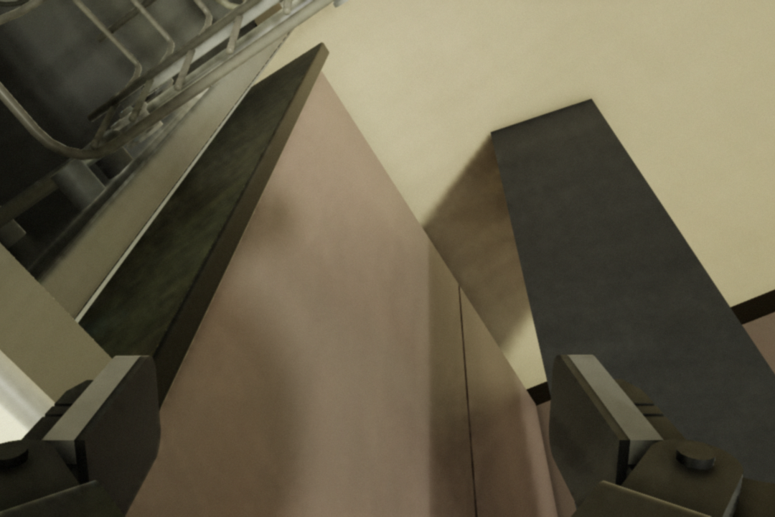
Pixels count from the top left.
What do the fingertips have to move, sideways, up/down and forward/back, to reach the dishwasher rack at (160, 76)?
11.7 centimeters left, then 6.2 centimeters up, then 29.8 centimeters forward
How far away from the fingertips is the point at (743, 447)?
Around 36.7 centimeters
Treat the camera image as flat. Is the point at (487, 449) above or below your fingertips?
Below
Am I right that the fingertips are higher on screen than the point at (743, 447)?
Yes
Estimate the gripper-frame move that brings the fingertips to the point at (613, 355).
18.7 centimeters right, then 13.9 centimeters down, then 36.1 centimeters forward
